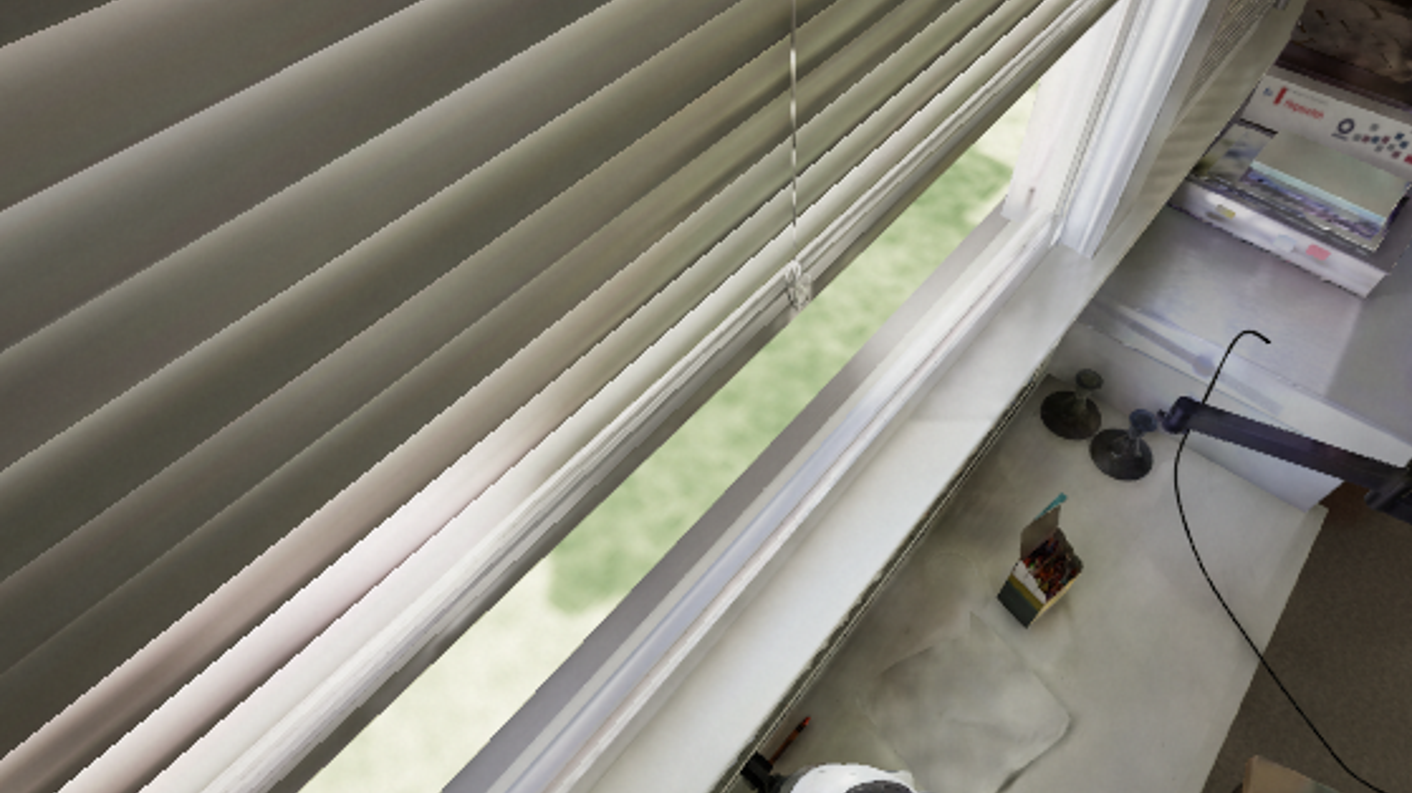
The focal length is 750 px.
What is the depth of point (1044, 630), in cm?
99.9
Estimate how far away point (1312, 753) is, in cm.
175.3
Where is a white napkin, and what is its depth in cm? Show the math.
Location: (961, 693)
Opposite edges: (907, 764), (1018, 659)
Size in pixels = √((1018 − 907)² + (764 − 659)²) = 153 px
Actual size ≈ 20.0 cm
Distance from the camera = focal length × actual size ÷ size in pixels = 750 × 20.0 ÷ 153 = 98.0 cm
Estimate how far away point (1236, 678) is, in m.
0.969
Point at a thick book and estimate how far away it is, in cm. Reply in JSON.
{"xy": [1238, 223], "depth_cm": 107.4}
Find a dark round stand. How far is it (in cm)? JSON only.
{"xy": [1125, 455], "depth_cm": 111.8}
